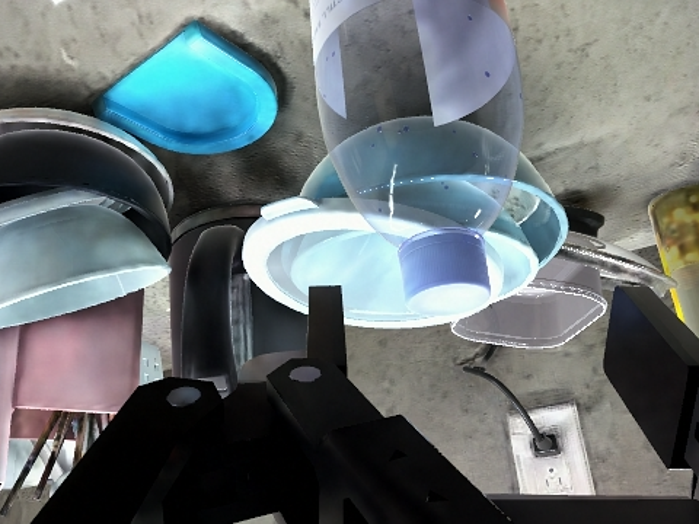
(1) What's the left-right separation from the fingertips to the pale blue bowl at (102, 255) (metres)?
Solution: 0.183 metres to the left
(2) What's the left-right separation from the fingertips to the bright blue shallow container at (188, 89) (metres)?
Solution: 0.129 metres to the left
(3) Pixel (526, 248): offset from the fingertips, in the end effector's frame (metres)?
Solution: 0.104 metres to the right, 0.108 metres down, 0.337 metres forward
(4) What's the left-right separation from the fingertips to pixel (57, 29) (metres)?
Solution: 0.200 metres to the left
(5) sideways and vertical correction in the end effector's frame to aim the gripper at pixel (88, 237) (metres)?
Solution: 0.193 metres to the left, 0.096 metres down
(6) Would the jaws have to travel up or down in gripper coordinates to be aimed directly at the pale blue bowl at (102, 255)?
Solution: down
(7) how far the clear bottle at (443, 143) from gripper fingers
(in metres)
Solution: 0.097 metres
